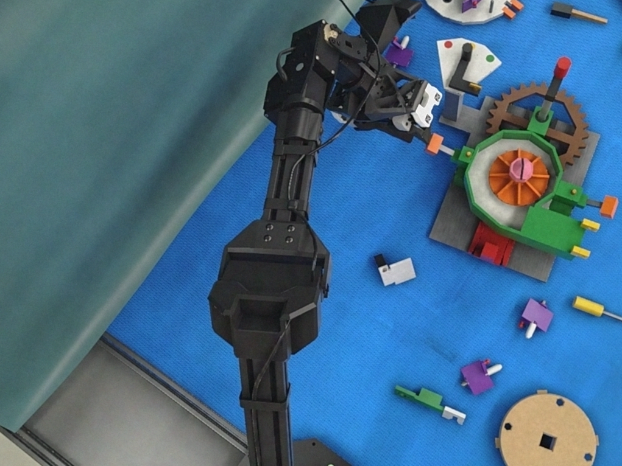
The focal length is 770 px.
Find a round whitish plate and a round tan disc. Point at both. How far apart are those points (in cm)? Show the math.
Round whitish plate: at (477, 9), depth ≈ 111.8 cm
Round tan disc: at (523, 437), depth ≈ 94.8 cm
Difference in the image plane ≈ 57.1 cm
Depth difference = 111.8 − 94.8 = 17.0 cm
Distance = √(difference in the image plane² + depth difference²) = √(57.1² + 17.0²) = 59.6 cm
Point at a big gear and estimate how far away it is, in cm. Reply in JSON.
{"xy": [550, 132], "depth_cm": 104.2}
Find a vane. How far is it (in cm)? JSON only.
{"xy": [539, 314], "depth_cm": 99.6}
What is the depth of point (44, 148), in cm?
77.4
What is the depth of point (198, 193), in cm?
107.9
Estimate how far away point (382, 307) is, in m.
1.030
